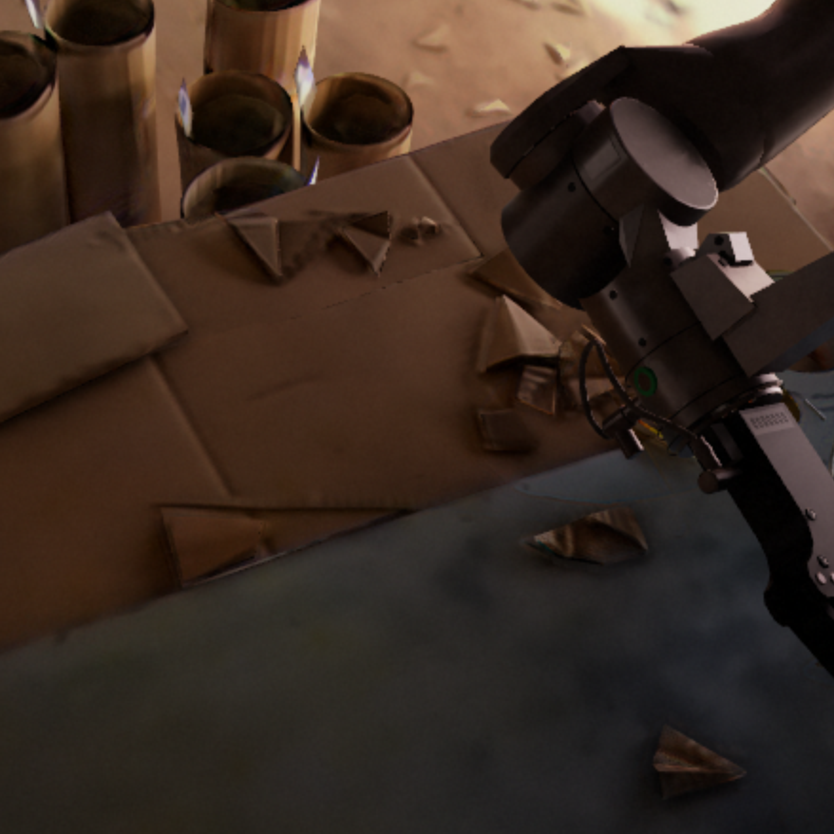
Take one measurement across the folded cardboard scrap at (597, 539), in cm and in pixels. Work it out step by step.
Physical size ≈ 5.3 cm
Edge pixels: (549, 552), (640, 528)
Apparent size = √((640 - 549)² + (552 - 528)²) = 94 px
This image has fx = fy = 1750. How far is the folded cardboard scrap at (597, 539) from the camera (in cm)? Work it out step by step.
Depth = focal length × physical size / apparent size = 1750 × 5.3 / 94 = 98.7 cm
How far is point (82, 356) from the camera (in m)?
1.018
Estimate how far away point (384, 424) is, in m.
1.004
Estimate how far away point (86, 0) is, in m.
1.851
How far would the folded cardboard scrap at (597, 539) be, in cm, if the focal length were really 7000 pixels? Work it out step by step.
Depth = focal length × physical size / apparent size = 7000 × 5.3 / 94 = 394.7 cm
